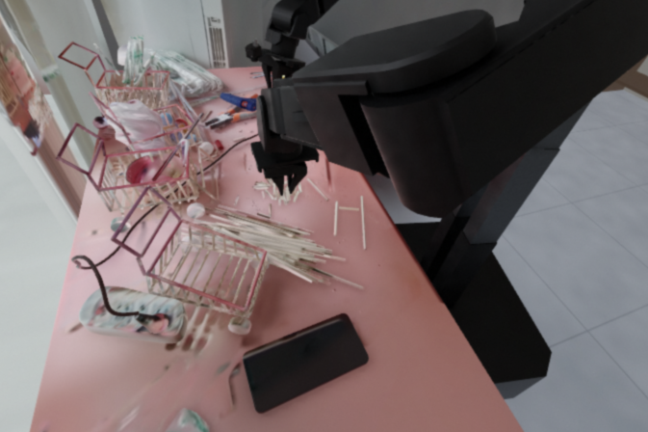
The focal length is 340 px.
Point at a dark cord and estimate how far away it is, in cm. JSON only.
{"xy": [104, 295], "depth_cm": 37.2}
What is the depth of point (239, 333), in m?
0.469
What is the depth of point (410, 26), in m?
0.248
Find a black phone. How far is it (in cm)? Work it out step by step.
Pixel: (279, 377)
Opposite edges: (248, 385), (357, 333)
Apparent size = √((357 − 248)² + (385 − 333)²) = 121 px
Actual size ≈ 15.8 cm
Depth = focal length × actual size / apparent size = 340 × 15.8 / 121 = 44.4 cm
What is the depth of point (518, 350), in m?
1.037
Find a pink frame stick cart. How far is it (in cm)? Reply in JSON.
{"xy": [194, 244], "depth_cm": 53.0}
